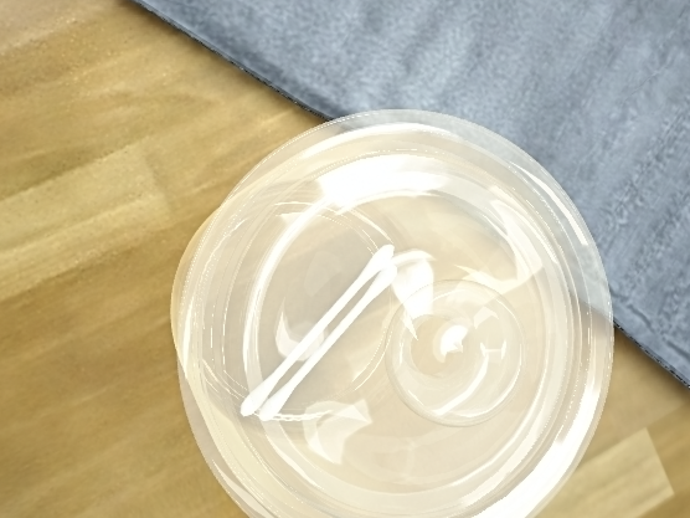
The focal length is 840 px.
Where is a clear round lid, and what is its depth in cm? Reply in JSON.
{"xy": [482, 375], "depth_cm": 14.5}
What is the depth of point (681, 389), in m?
0.298
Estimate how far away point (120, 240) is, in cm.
25.5
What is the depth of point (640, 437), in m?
0.294
